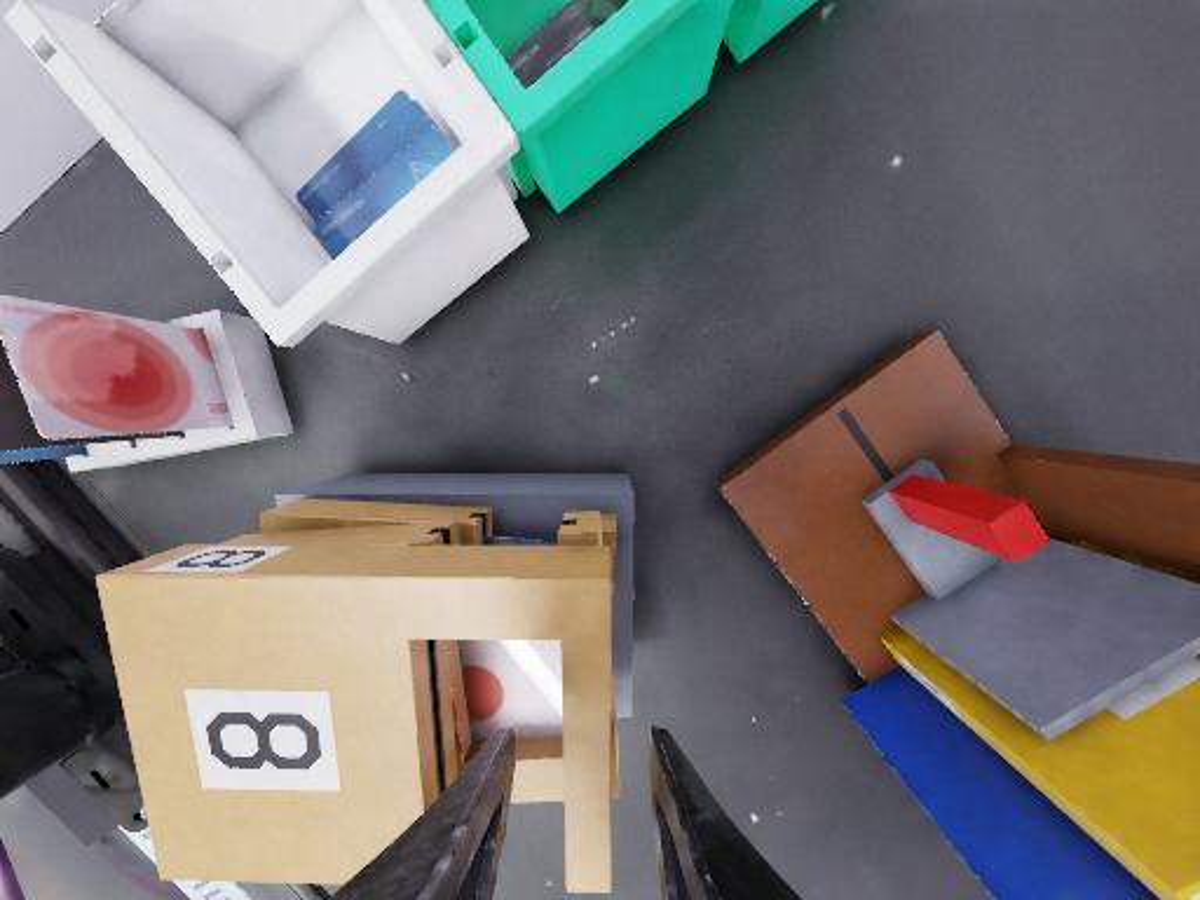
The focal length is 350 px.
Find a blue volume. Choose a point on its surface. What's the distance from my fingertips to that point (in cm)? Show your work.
Where the fingertips would meet: at (582, 746), depth ~ 10.6 cm
Blue volume: at (959, 769), depth ~ 16.9 cm
Forward = object depth - fingertip depth = 16.9 - 10.6 = 6.3 cm
Right of the fingertips ~ 17.7 cm
Down from the fingertips ~ 6.3 cm
Total distance = sqrt(forward**2 + right**2 + down**2) = sqrt(6.3**2 + 17.7**2 + 6.3**2) = 19.8 cm
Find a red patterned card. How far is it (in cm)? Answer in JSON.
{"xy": [73, 399], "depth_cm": 14.2}
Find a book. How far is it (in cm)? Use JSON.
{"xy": [1098, 776], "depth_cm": 12.9}
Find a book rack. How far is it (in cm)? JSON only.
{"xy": [866, 498], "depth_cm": 20.6}
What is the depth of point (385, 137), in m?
0.194
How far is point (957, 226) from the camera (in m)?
0.200
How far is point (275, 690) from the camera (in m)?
0.111
